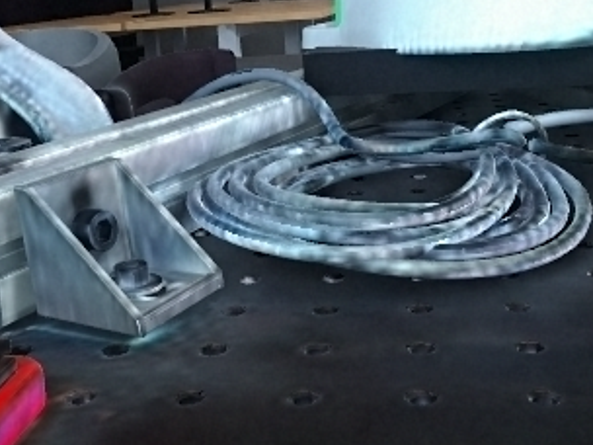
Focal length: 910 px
Hey, which is nearer the camera, the grey cable coil at [340, 223] or the spot at [135, 356]?
A) the grey cable coil at [340, 223]
B) the spot at [135, 356]
B) the spot at [135, 356]
how far is the spot at [315, 178] from the grey cable coil at [340, 223] in real life
A) 4.3 cm
B) 9.3 cm
B) 9.3 cm
Does the camera see the spot at [389, 348] at a greater distance than the spot at [453, 420]?
A) No
B) Yes
B) Yes
